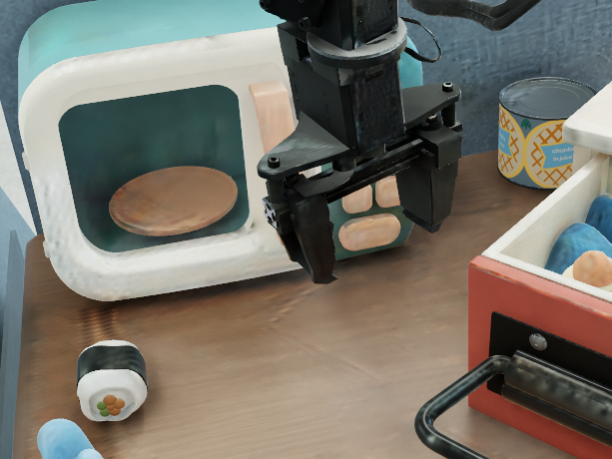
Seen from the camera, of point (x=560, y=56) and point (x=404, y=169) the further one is point (x=560, y=56).
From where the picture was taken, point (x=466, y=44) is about 64.5 cm away.
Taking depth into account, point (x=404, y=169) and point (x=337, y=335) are 12.2 cm apart.
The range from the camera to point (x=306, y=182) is 39.2 cm.
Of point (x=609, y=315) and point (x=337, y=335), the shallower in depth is point (x=609, y=315).
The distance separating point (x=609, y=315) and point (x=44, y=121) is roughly 28.5 cm.
